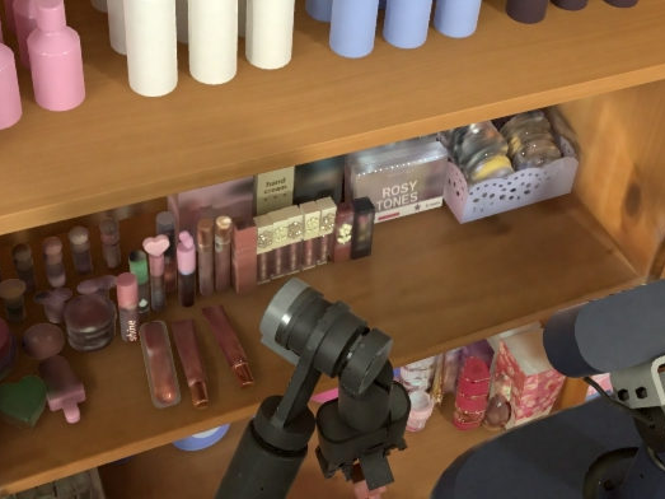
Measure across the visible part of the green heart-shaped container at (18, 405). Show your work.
True size ≈ 5.1 cm
Edge pixels: (7, 422), (31, 375)
Size in pixels = √((31 − 7)² + (422 − 375)²) = 53 px
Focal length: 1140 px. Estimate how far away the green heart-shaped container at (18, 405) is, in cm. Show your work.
Distance = focal length × true size / size in pixels = 1140 × 5.1 / 53 = 109.7 cm
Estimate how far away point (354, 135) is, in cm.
98.3
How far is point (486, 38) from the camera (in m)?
1.10
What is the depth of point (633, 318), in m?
0.67
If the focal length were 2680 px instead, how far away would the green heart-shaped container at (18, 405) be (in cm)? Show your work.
Distance = focal length × true size / size in pixels = 2680 × 5.1 / 53 = 257.9 cm
